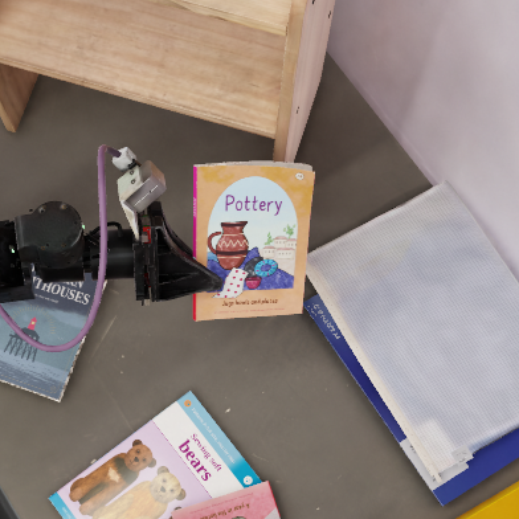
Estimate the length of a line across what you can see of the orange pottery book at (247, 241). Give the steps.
True span ≈ 13.3 cm
Opposite edges: (193, 241), (308, 241)
Span in the image = 308 - 193 = 115 px
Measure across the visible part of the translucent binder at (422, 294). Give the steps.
True span ≈ 32.9 cm
Opposite edges: (374, 218), (510, 432)
Span in the image = sqrt((510 - 374)^2 + (432 - 218)^2) = 254 px
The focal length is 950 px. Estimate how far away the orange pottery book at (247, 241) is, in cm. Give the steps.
Depth = focal length * true span / span in the image = 950 * 13.3 / 115 = 109.9 cm
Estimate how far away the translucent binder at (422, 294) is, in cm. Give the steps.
Depth = focal length * true span / span in the image = 950 * 32.9 / 254 = 123.1 cm
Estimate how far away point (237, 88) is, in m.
1.111
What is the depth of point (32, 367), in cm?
125.5
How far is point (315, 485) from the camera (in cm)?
121.3
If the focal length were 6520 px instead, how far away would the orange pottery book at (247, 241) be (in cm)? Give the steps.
Depth = focal length * true span / span in the image = 6520 * 13.3 / 115 = 754.1 cm
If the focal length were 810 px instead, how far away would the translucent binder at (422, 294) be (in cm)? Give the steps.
Depth = focal length * true span / span in the image = 810 * 32.9 / 254 = 104.9 cm
